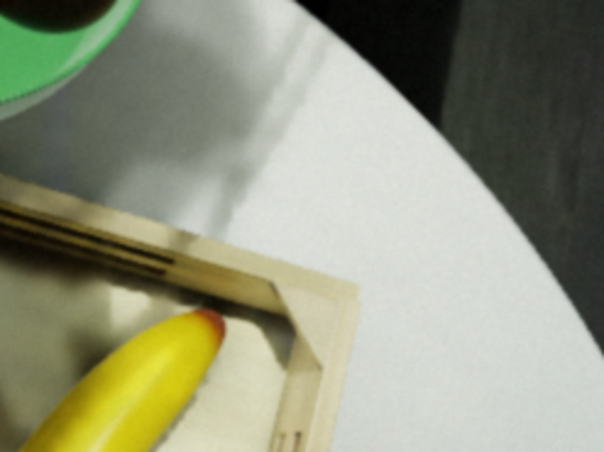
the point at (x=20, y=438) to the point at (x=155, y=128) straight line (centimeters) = 13.4
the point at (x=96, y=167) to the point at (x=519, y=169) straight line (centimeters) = 105.5
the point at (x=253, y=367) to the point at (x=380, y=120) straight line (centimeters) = 13.4
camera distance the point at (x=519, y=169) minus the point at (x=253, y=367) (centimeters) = 97.0
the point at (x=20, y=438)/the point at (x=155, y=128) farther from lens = point at (x=155, y=128)
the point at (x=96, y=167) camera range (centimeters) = 36.4
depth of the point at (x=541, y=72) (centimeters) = 138.8
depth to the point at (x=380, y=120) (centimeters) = 41.1
